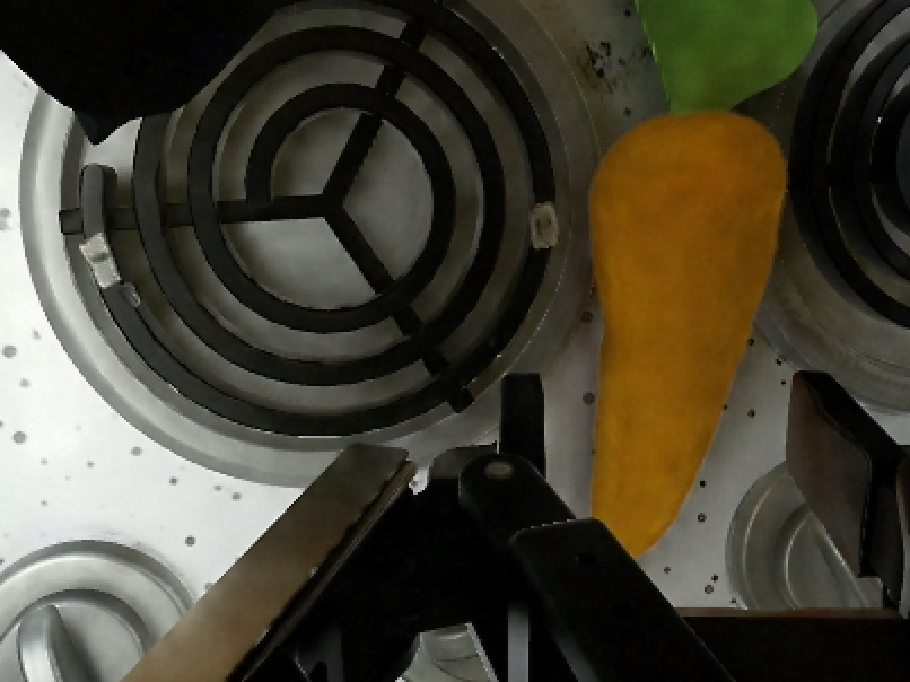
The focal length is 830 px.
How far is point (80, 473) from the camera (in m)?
0.194
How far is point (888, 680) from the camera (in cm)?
8.4
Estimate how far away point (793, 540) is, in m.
0.217
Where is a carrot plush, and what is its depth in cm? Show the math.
Pixel: (678, 292)
Opposite edges: (589, 217), (778, 238)
Span in pixels = sqrt((778 - 589)^2 + (238 - 217)^2) = 190 px
True span ≈ 4.2 cm
Distance = focal length * true span / span in pixels = 830 * 4.2 / 190 = 18.3 cm
